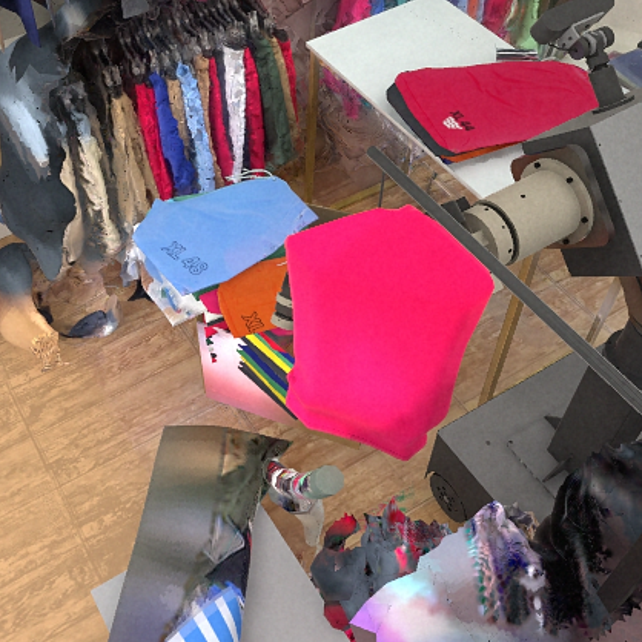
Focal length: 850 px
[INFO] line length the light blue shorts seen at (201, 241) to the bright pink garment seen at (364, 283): 1.0 metres.
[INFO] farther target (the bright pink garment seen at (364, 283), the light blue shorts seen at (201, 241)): The light blue shorts.
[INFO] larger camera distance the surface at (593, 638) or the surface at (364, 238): The surface at (593, 638).
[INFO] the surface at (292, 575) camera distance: 1.8 metres.
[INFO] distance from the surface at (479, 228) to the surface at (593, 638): 0.7 metres.
